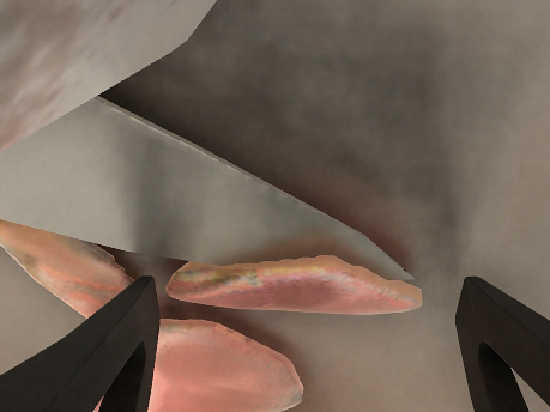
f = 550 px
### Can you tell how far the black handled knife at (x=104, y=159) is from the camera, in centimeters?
approx. 9.5cm

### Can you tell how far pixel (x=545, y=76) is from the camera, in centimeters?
approx. 9.8cm

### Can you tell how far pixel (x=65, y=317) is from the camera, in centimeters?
approx. 14.2cm

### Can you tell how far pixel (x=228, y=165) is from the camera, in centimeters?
approx. 9.6cm

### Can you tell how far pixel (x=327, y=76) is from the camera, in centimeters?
approx. 9.7cm

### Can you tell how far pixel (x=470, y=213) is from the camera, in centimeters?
approx. 11.9cm

